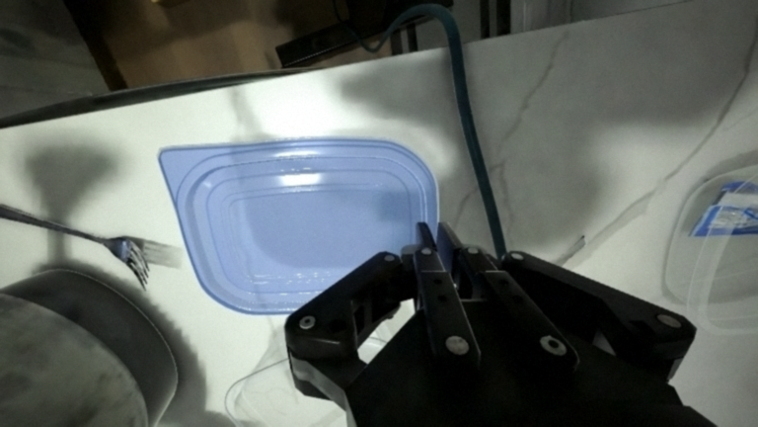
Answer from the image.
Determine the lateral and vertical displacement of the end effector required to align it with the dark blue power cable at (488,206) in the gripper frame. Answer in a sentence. In the gripper's own frame, pointing the fingers straight at the dark blue power cable at (488,206) calls for a shift of 4.7cm to the right and 1.0cm up.
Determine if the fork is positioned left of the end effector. yes
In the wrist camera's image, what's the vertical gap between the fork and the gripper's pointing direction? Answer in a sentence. The vertical component of the fork's offset from the gripper axis, in the wrist image, is 3.0cm down.
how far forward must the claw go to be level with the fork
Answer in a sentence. Counting only the direction the gripper points, the fork is ahead of the jaw tips by 4.3cm.
